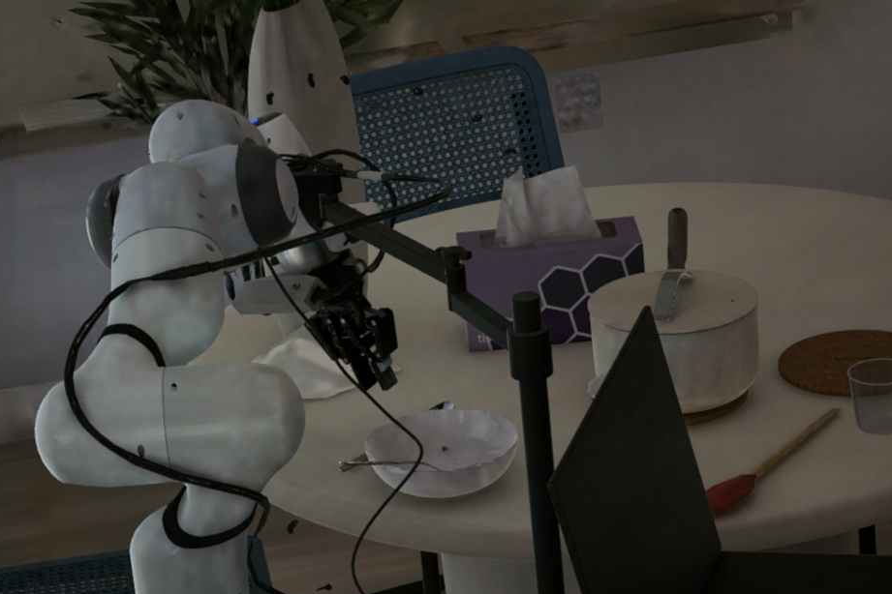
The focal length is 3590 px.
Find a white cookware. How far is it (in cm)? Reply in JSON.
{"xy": [705, 295], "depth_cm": 426.8}
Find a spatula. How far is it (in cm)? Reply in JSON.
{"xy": [726, 498], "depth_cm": 401.0}
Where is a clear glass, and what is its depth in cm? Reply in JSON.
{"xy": [873, 413], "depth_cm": 414.5}
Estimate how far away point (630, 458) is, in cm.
337.0
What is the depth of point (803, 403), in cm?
426.7
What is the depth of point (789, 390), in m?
4.307
